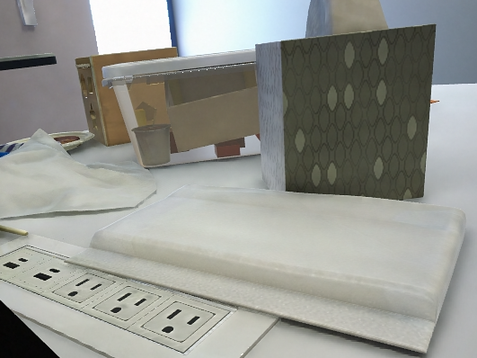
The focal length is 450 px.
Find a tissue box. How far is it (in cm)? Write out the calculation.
Pixel: (373, 133)
Opposite edges: (258, 120), (430, 111)
Size in the image = sqrt((430 - 258)**2 + (120 - 111)**2) = 172 px
Actual size ~ 14.4 cm
Distance = focal length * actual size / size in the image = 450 * 14.4 / 172 = 37.7 cm
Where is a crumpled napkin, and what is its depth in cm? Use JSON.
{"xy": [63, 183], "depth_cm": 45.9}
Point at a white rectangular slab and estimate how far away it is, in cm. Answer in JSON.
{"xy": [348, 261], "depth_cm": 24.1}
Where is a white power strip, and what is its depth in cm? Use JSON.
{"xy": [98, 317], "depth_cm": 24.1}
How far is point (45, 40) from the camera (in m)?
1.961
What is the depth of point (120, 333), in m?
0.224
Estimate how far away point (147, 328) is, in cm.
22.6
